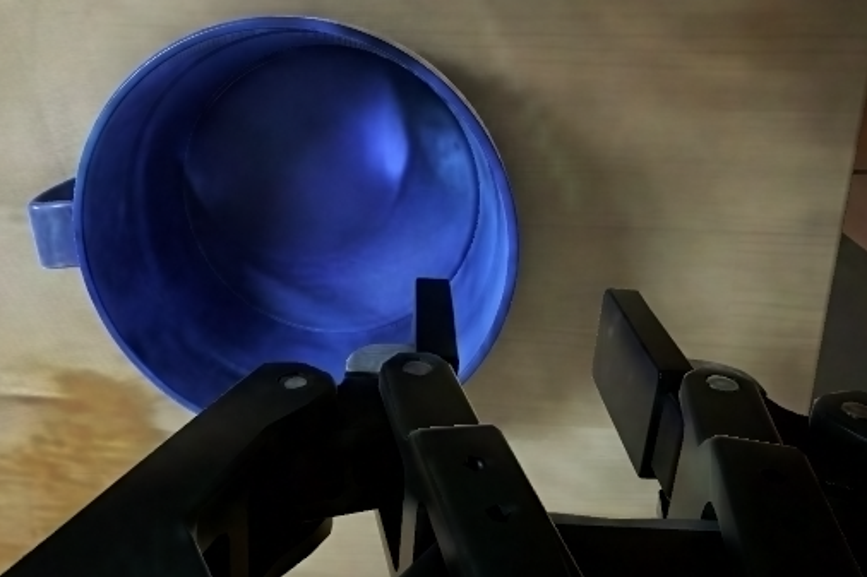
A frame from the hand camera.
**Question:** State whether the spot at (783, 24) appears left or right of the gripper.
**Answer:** Right, that's it.

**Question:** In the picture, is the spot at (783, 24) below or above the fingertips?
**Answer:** The spot at (783, 24) appears above the fingertips in the picture.

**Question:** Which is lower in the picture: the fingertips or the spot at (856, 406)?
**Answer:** The spot at (856, 406) is lower in the picture.

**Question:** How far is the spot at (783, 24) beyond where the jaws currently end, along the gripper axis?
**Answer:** Approximately 0.063 m.

